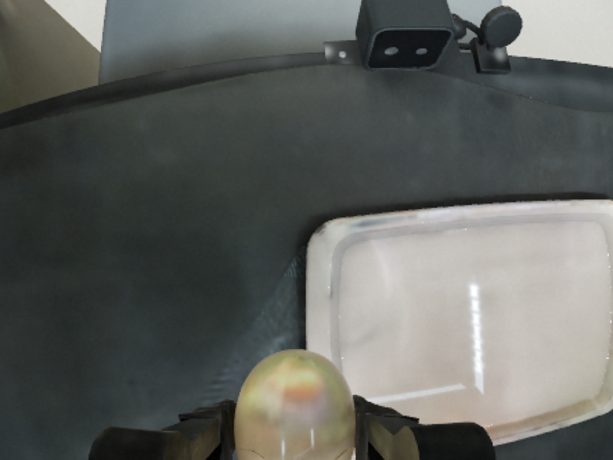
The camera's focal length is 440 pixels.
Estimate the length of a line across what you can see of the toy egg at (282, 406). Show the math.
True size ≈ 3.9 cm
Endpoints: (236, 406), (353, 406)
Size in pixels = 353 - 236 = 117 px
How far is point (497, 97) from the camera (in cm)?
24.1
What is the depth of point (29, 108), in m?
0.23
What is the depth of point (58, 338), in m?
0.25
